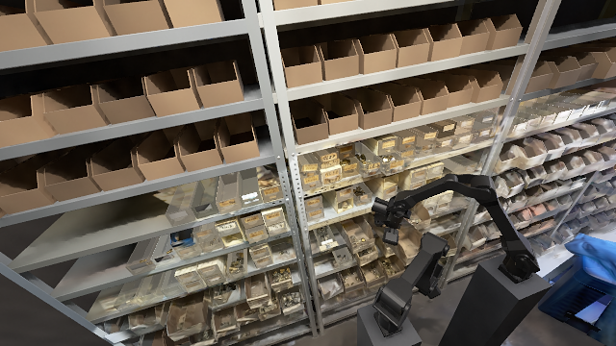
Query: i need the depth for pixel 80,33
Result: 50.5 centimeters
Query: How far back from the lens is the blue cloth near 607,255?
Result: 130.6 centimeters
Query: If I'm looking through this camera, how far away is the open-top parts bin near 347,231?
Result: 120.2 centimeters
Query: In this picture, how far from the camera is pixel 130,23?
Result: 52.7 centimeters
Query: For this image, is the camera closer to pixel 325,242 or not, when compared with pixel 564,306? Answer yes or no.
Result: yes
